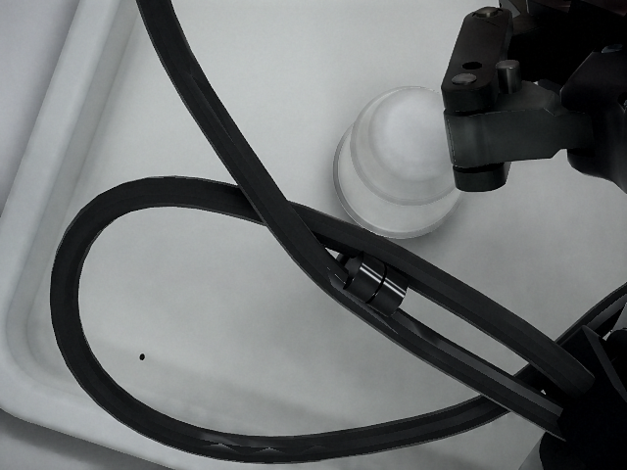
Prompt: What is the distance between the camera and point [217, 224]? (Unit: centimeters) Number only.
Response: 54.3

Prompt: Is the camera more than 40cm away from point [109, 94]?
Response: Yep

Prompt: Say the depth of point [418, 324]. (Unit: centimeters) Number only.
Response: 27.6

Prompt: Estimate how far from the lens point [427, 360] is. (Unit: centimeters) Number only.
Response: 27.5

